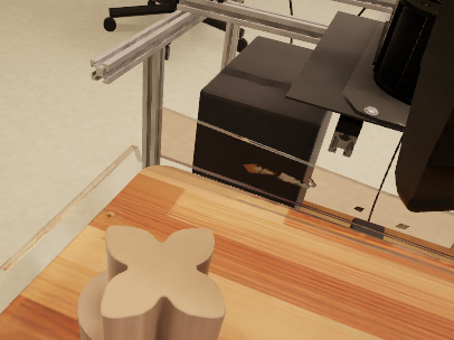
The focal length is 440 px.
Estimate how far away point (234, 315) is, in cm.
22.4
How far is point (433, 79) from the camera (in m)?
0.087
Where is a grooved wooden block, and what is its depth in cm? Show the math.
Pixel: (175, 327)
Edge pixels: (102, 301), (224, 301)
Span in the image = 224 - 102 = 122 px
Actual span ≈ 2.4 cm
Distance from the camera = focal length * actual span / span in the image = 440 * 2.4 / 122 = 8.7 cm
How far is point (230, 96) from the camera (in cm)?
55.2
